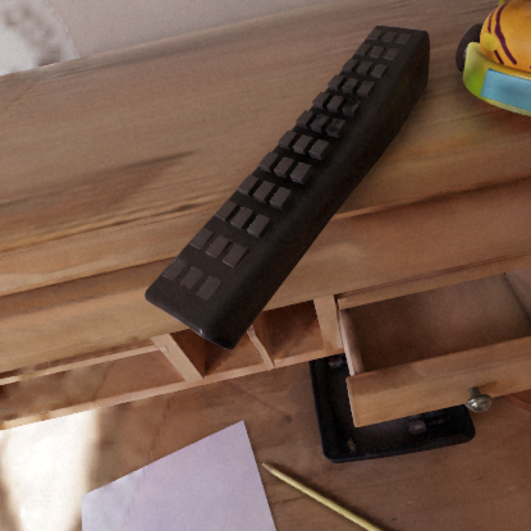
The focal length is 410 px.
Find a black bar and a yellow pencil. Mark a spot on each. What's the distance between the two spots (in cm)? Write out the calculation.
Black bar: pixel (250, 273), depth ~ 15.9 cm
Yellow pencil: pixel (285, 476), depth ~ 49.4 cm
Offset in the image plane ~ 28.2 cm
Depth offset = 49.4 - 15.9 = 33.5 cm
Total distance = sqrt(offset in the image plane**2 + depth offset**2) = sqrt(28.2**2 + 33.5**2) = 43.8 cm
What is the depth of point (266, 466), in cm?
50.5
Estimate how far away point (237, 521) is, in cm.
47.5
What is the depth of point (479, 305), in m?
0.430
